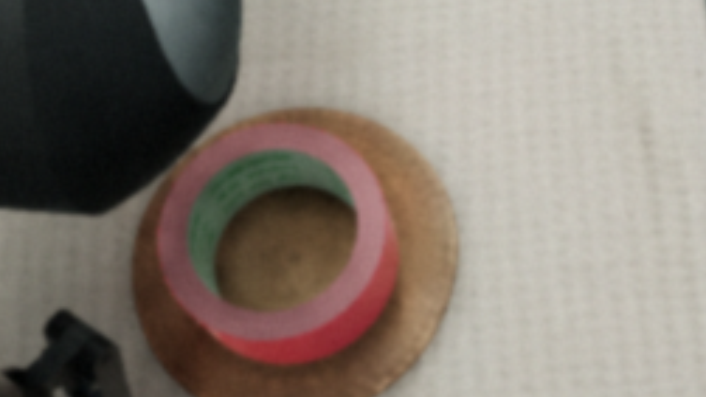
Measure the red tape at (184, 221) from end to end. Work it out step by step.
Real size ~ 11.0 cm
Endpoints: (196, 157), (368, 329)
Size in the image = sqrt((368 - 196)**2 + (329 - 157)**2) = 243 px
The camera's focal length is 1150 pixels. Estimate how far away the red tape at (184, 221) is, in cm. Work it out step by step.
Distance = focal length * real size / size in the image = 1150 * 11.0 / 243 = 52.1 cm
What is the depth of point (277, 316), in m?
0.492
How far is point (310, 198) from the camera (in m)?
0.560
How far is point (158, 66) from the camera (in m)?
0.233
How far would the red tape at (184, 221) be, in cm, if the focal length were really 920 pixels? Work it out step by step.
Distance = focal length * real size / size in the image = 920 * 11.0 / 243 = 41.6 cm
